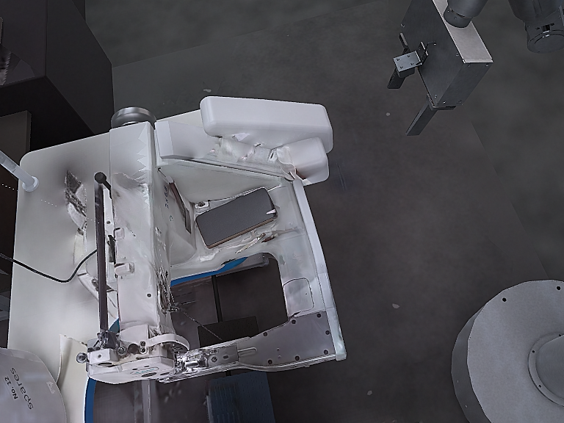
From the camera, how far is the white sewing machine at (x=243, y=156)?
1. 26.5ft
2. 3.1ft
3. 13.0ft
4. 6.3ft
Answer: 2. 3.1ft
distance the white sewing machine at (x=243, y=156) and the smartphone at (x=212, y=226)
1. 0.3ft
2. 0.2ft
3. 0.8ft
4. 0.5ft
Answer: 4. 0.5ft
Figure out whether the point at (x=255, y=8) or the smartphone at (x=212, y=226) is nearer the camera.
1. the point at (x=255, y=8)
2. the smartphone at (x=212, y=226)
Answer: 2. the smartphone at (x=212, y=226)
